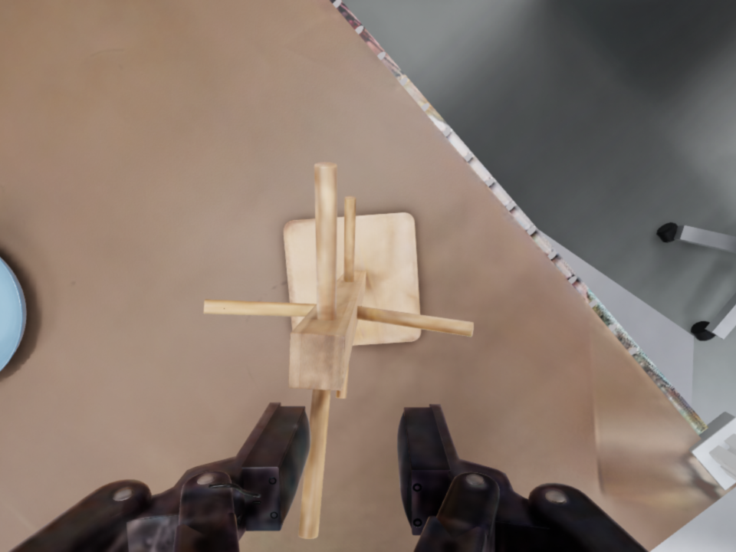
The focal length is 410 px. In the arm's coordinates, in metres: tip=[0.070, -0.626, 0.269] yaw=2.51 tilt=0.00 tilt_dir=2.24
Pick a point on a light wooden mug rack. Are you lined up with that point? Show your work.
Light wooden mug rack: pixel (363, 267)
Where the gripper would land: (372, 298)
Offset right in the image ≈ -0.011 m
Offset up in the image ≈ 0.038 m
Image right, in the arm's axes = (cos(yaw), sin(yaw)) = (cos(2.51), sin(2.51)) = (-0.807, 0.590)
Image up, in the arm's axes = (-sin(yaw), cos(yaw)) = (-0.590, -0.807)
Move = offset right × image right + offset up × image up = -0.011 × (-0.807, 0.590) + 0.038 × (-0.590, -0.807) = (-0.014, -0.037) m
Goal = tip + move = (0.070, -0.626) + (-0.014, -0.037) = (0.056, -0.663) m
Length of the move = √((-0.014)² + (-0.037)²) = 0.040 m
Lined up (within 0.02 m)? 0.040 ≥ 0.02, so no
